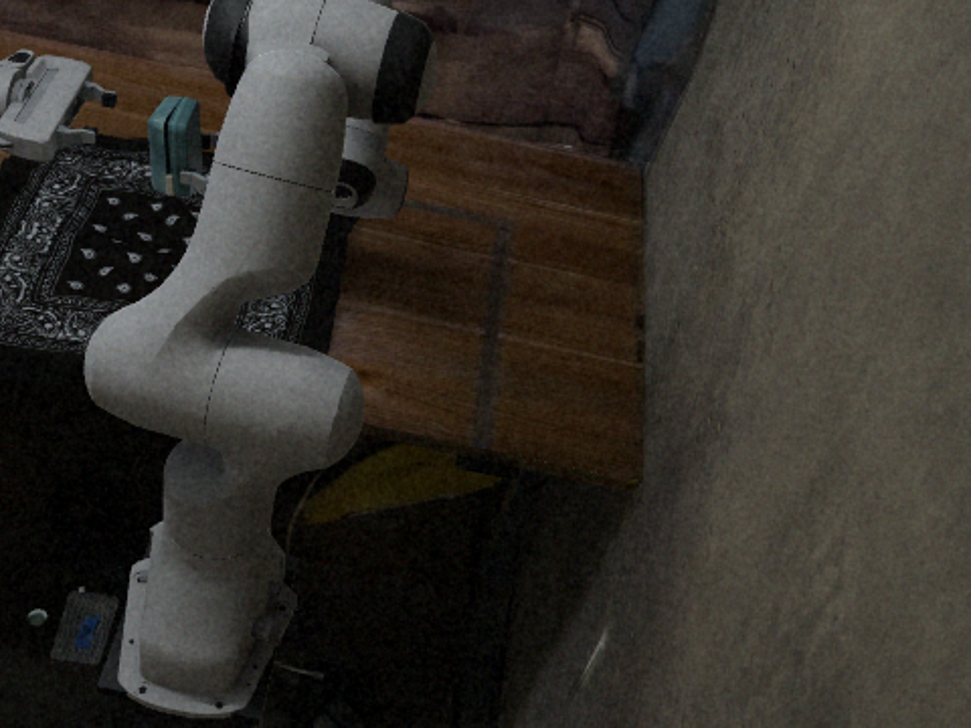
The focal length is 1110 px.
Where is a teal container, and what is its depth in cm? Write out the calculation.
Position in the image: (179, 114)
Edge pixels: (172, 97), (177, 195)
Size in pixels = √((177 - 172)² + (195 - 97)²) = 98 px
True size ≈ 13.1 cm
Depth = focal length · true size / size in pixels = 1110 · 13.1 / 98 = 148.4 cm
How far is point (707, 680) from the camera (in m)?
1.03
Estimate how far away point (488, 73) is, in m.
1.91
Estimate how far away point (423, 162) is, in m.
1.88
